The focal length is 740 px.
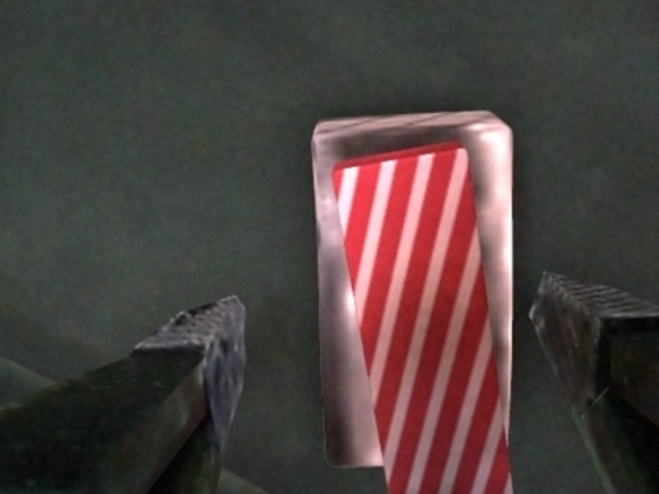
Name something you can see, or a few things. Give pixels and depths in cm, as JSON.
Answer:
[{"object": "striped block", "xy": [452, 225], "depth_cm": 12.9}]

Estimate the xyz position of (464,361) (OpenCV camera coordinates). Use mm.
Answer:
(25, 21, 136)

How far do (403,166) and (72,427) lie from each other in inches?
2.66

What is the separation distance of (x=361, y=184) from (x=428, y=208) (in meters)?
0.012

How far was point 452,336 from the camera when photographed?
5.31 inches

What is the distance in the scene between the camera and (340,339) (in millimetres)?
144

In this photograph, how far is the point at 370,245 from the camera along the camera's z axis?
0.131m

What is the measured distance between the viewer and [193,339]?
0.121m

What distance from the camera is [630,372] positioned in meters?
0.108

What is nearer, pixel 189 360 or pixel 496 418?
pixel 189 360

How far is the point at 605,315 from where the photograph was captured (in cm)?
11.4

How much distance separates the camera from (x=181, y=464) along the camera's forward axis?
12.0cm

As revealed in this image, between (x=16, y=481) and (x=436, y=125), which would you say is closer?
(x=16, y=481)

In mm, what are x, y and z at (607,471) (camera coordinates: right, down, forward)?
(45, 37, 119)

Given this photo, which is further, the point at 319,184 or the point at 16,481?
the point at 319,184

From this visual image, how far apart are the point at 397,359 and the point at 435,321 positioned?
1.0 cm

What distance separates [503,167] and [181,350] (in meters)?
0.065

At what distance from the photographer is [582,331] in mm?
118
